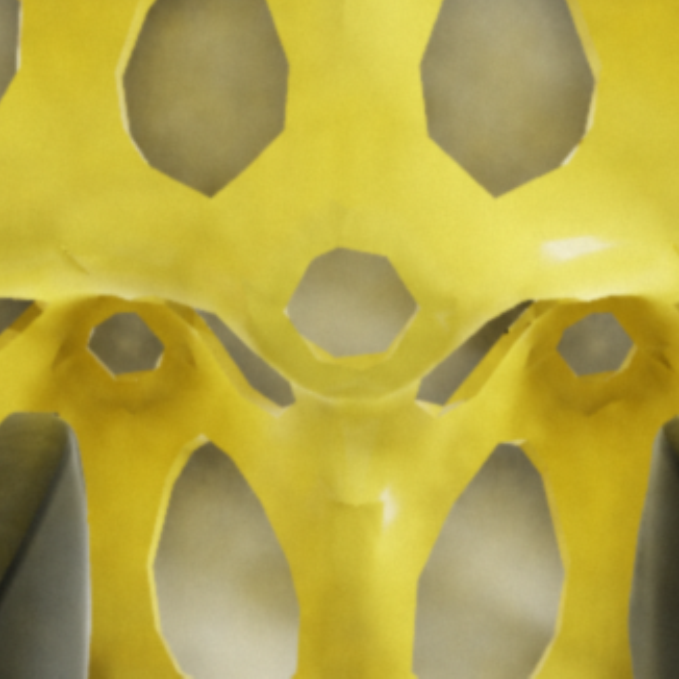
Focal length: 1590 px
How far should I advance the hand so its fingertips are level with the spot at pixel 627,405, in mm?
37mm
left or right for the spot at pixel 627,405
Right
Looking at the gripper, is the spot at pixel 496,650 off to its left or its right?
Right
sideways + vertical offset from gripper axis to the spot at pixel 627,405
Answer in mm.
27mm to the right / 11mm down
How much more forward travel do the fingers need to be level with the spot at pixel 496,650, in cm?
3.9cm
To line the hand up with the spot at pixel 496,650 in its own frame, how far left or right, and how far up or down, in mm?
16mm to the right / 44mm down
